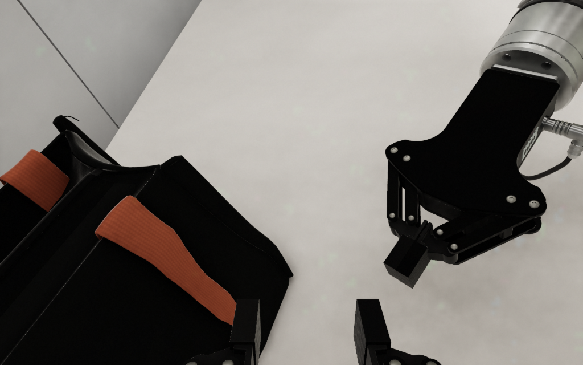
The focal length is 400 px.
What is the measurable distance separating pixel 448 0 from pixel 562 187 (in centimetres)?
32.8

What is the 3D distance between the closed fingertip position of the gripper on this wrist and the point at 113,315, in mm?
140

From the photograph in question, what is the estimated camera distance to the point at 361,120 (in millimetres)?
457

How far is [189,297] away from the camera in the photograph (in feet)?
0.887

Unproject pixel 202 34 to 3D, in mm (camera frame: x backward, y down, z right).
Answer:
(-632, -236, -142)

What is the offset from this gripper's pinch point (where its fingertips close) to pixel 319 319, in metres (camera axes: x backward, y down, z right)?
(-0.190, 0.065, 0.018)

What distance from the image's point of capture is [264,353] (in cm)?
32.6

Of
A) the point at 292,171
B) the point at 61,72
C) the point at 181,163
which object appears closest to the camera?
the point at 181,163

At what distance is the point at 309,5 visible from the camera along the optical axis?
0.621 m

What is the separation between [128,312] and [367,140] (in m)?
0.298

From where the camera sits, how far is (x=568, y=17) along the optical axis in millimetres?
229

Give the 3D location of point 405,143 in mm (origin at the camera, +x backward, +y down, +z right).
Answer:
(-242, -24, 70)

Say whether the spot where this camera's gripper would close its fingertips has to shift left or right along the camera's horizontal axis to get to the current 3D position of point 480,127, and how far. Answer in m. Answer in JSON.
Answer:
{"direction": "right", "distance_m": 0.104}

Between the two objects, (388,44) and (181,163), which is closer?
(181,163)

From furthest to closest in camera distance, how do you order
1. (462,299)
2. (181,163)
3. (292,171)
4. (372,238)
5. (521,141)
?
(292,171) > (372,238) > (462,299) > (181,163) > (521,141)

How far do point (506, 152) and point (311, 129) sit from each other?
27.0cm

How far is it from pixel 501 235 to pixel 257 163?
11.35 inches

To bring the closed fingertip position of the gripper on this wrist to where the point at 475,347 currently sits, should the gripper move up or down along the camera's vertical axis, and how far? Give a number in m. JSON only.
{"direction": "down", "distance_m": 0.074}

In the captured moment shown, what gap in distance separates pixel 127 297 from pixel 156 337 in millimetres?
33

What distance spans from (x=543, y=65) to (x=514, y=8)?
36.5 cm

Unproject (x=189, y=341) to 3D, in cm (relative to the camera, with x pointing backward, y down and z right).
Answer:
(-26.8, 10.7, -6.9)

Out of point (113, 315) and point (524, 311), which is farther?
point (524, 311)

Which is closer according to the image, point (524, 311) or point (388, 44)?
point (524, 311)

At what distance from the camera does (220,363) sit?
11.6 centimetres

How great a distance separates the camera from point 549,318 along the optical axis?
0.300 m

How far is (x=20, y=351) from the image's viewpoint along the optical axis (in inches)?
7.60

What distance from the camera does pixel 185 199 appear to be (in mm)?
269
